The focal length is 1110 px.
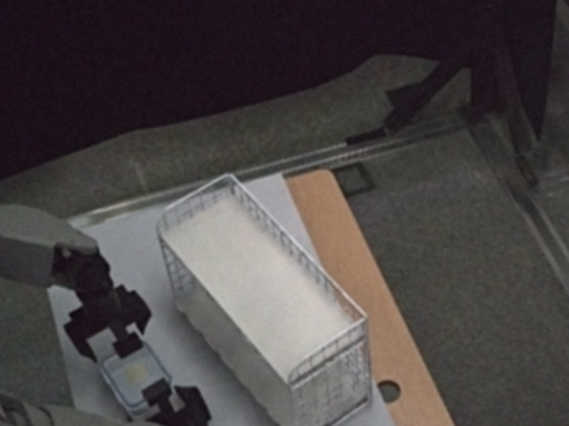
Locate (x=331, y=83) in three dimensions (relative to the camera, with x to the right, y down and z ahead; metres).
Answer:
(0.143, -0.392, 3.377)

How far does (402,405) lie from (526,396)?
790 mm

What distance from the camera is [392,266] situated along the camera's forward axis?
2.90 m

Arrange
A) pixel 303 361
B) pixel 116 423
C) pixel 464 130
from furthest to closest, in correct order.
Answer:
pixel 464 130 → pixel 303 361 → pixel 116 423

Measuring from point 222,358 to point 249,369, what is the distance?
0.198ft

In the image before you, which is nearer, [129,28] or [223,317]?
[223,317]

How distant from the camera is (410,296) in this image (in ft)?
9.30

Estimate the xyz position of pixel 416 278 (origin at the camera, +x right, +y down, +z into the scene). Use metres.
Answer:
(0.341, 0.171, 2.869)

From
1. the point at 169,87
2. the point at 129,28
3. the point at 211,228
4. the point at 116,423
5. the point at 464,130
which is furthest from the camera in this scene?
the point at 464,130

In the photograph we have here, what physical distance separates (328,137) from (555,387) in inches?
40.30

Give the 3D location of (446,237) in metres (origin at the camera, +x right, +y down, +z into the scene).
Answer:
(0.433, 0.065, 2.951)

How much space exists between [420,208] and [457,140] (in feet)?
0.92

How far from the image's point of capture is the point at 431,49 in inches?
120.14

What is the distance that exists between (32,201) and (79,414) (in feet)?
5.53

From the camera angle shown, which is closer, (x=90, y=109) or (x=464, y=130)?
(x=90, y=109)

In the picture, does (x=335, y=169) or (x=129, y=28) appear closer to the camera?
(x=129, y=28)

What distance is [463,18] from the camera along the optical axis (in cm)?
301.2

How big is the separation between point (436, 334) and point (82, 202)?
42.07 inches

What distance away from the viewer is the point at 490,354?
2698mm

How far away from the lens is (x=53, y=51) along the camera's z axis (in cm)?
276.4

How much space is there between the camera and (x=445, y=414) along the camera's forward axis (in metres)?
1.91

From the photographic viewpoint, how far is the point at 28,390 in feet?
9.02

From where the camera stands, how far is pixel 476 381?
2.65 m
